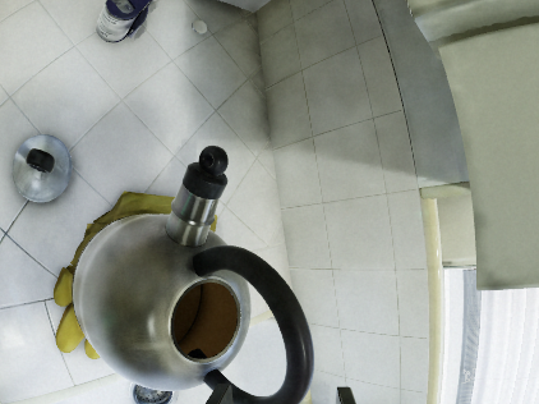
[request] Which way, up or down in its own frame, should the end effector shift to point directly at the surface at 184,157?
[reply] up
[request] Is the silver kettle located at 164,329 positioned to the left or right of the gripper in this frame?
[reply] left
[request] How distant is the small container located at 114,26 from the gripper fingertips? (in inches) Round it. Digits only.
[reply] 16
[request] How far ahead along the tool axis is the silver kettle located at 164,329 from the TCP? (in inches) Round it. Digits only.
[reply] 3
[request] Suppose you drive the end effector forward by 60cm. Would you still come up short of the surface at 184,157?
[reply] nope
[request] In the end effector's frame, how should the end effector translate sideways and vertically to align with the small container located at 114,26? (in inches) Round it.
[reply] left 9 / up 13
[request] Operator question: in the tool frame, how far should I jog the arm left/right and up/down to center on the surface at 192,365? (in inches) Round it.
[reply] left 3 / down 1
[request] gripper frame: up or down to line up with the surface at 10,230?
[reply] up
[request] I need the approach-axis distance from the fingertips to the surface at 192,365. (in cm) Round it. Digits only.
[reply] 9
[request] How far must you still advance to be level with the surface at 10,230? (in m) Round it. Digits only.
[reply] 0.05
